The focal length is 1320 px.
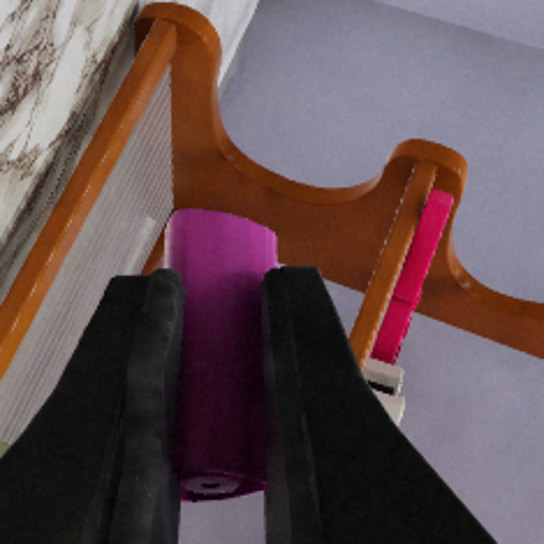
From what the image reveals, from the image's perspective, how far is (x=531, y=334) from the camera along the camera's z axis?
73.7 cm

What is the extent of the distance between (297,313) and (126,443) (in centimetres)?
2.7

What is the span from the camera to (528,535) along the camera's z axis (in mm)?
788

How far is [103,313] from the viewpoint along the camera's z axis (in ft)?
0.439

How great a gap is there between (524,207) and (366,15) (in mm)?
184

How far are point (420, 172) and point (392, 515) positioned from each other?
0.539 m

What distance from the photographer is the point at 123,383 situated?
0.122 m

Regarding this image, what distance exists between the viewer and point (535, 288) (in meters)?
0.859

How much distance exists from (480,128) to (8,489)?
828mm

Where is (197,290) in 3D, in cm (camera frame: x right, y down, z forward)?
(-0.8, 0.2, 14.3)

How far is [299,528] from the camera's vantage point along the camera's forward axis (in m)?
0.104

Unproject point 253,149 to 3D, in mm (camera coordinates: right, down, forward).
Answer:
(-13, -83, 895)

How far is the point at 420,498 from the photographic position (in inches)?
4.19

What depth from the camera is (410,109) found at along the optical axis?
3.000 ft
